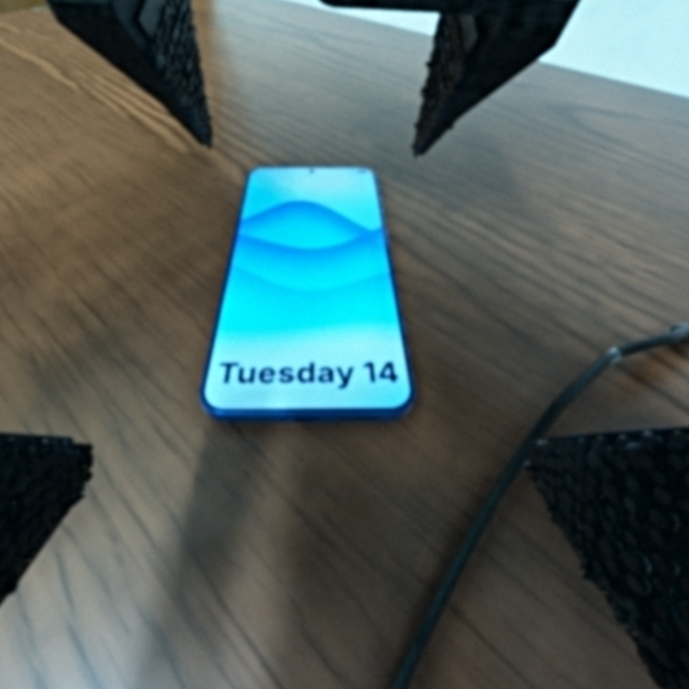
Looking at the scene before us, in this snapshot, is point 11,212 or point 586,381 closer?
point 586,381

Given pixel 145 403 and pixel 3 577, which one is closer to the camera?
pixel 3 577

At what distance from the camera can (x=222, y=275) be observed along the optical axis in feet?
0.582

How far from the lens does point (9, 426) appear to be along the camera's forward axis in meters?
0.130

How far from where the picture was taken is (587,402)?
0.150 metres

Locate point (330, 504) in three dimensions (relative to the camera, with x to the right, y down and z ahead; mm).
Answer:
(-5, 47, 123)

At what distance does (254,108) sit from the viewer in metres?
0.287

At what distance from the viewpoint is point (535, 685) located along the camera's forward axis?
0.103 metres

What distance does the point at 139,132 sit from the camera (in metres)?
0.257

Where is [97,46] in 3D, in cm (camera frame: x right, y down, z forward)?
(-7.6, -9.2, 10.5)

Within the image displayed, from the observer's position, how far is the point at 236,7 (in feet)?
1.545

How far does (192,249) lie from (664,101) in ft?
1.337

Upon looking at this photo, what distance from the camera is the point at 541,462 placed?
0.087 metres

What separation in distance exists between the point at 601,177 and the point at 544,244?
0.090m

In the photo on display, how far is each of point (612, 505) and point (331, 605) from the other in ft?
0.249

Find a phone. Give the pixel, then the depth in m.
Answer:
(307, 262), 0.173 m

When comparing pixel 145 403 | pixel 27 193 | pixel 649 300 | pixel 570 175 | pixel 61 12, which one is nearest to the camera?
pixel 61 12

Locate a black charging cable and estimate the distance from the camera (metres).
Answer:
(480, 522), 0.109 metres

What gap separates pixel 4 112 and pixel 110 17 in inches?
10.94
